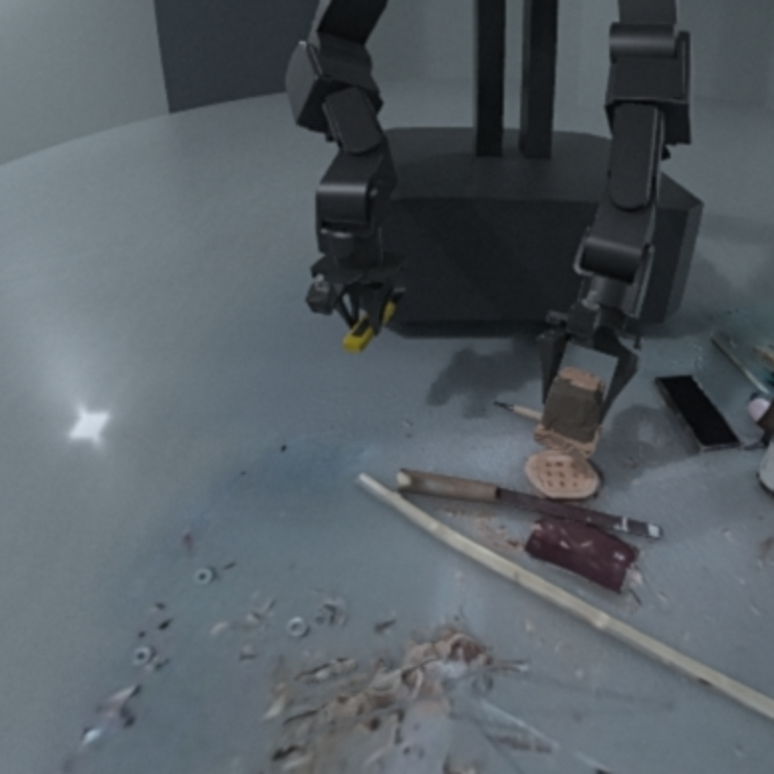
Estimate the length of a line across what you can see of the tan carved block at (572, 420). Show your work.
Physical size ≈ 9.5 cm
Opposite edges: (560, 452), (591, 371)
Size in pixels = √((591 - 560)² + (452 - 371)²) = 87 px
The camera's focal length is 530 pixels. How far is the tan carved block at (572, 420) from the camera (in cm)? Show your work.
Distance = focal length · physical size / size in pixels = 530 · 9.5 / 87 = 57.9 cm
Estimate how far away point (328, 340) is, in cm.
90.6
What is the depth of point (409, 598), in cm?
53.1
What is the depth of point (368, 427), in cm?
73.4
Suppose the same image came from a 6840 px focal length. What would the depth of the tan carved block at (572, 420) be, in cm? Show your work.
Distance = focal length · physical size / size in pixels = 6840 · 9.5 / 87 = 746.9 cm
